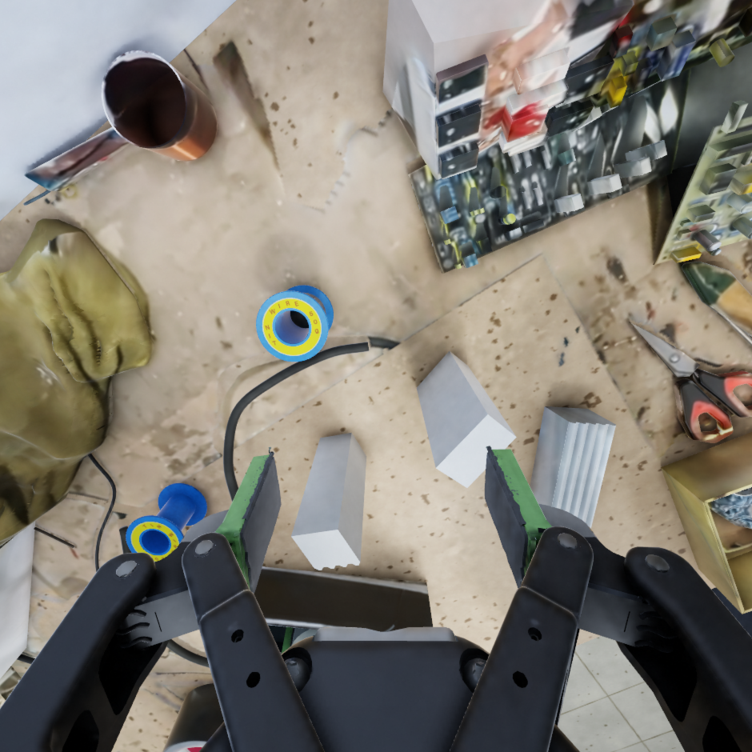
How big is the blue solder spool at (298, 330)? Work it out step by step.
Physical size ≈ 5.0 cm
Edges: (283, 291), (309, 358)
Apparent size = √((309 − 283)² + (358 − 291)²) = 72 px
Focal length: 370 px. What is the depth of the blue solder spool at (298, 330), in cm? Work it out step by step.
Depth = focal length × physical size ÷ apparent size = 370 × 5.0 ÷ 72 = 25.7 cm
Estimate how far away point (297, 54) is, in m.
0.25
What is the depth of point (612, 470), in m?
0.32
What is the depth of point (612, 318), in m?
0.29
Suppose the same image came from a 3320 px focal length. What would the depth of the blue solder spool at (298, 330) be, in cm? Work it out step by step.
Depth = focal length × physical size ÷ apparent size = 3320 × 5.0 ÷ 72 = 230.6 cm
